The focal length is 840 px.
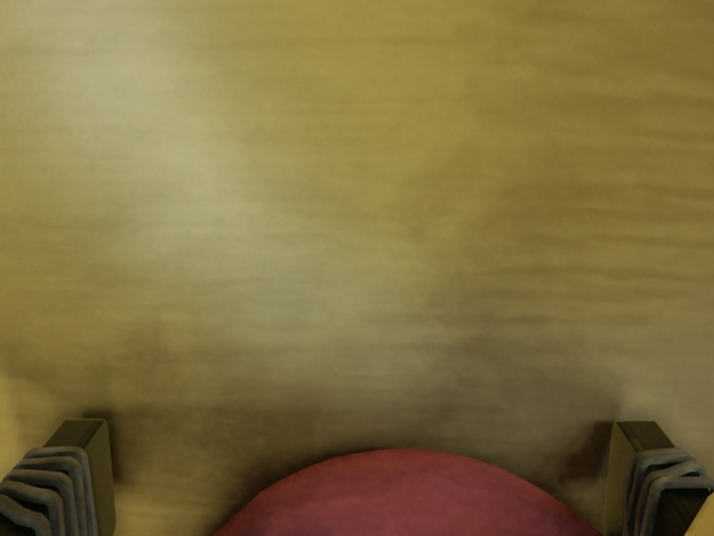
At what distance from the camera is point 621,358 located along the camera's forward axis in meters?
0.142

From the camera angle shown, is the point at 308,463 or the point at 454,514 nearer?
the point at 454,514

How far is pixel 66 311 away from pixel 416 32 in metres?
0.072

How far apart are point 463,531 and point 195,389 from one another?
2.08 inches

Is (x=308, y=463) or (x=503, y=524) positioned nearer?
(x=503, y=524)

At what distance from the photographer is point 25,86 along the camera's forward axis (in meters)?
0.123

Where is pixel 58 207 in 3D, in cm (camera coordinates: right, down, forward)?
(-4.6, -0.9, 13.1)

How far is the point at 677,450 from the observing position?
12.7cm

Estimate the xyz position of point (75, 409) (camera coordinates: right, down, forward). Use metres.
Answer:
(-0.049, 0.024, 0.146)

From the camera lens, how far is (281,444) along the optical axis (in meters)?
0.149

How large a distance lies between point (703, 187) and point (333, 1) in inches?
2.49

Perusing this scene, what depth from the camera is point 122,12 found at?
0.119 metres

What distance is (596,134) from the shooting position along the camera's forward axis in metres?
0.126

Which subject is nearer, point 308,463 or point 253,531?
point 253,531

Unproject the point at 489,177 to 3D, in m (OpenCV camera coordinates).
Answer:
(0.020, -0.014, 0.129)

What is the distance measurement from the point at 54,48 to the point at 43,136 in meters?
0.013

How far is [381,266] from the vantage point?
0.135 metres

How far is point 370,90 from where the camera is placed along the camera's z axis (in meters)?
0.124

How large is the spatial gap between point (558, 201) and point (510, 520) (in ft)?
0.160

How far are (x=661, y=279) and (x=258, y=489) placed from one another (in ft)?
0.260

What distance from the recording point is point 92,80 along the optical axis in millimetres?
123
